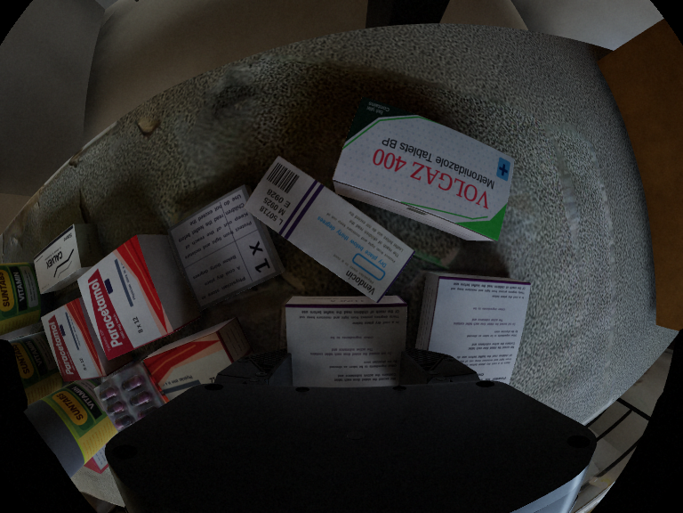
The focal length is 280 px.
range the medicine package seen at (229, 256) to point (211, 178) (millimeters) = 65
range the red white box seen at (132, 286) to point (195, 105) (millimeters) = 155
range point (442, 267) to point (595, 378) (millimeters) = 257
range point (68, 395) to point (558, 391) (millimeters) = 500
